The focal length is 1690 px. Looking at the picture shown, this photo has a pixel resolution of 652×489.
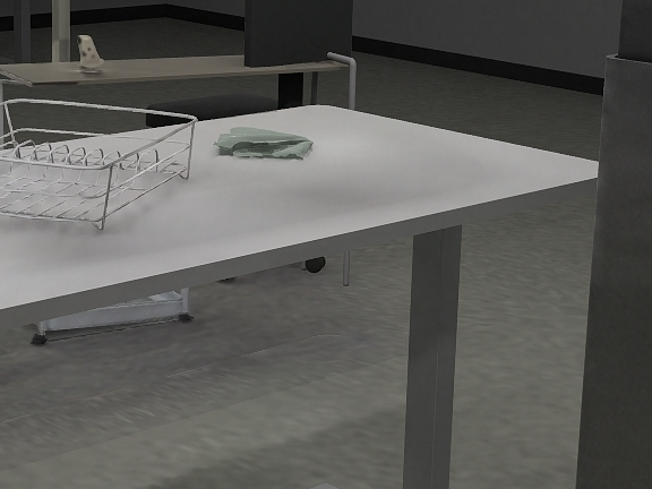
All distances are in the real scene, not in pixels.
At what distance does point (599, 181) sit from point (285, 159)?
94.2cm

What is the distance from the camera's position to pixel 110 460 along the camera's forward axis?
341.5 centimetres

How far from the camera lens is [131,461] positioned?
3412 mm

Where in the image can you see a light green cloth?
(260, 146)

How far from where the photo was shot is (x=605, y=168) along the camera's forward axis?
175.2cm

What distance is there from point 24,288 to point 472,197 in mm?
752

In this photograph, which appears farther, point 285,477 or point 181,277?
point 285,477

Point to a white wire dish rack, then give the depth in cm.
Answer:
(18, 157), 249.2 cm

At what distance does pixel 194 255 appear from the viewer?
6.808 feet

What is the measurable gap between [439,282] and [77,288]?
1058mm

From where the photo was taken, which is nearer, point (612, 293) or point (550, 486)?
point (612, 293)

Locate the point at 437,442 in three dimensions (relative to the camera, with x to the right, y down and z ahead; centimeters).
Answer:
(19.4, 34.4, 295.0)

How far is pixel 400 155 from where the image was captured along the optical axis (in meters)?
2.69

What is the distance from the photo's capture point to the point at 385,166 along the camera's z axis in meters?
2.60

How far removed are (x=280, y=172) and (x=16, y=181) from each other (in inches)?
16.09

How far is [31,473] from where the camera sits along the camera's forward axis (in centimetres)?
333.6

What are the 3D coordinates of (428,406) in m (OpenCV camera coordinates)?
(0.178, 0.282, 2.936)

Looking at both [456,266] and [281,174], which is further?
[456,266]

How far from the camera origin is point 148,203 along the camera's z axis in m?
2.33
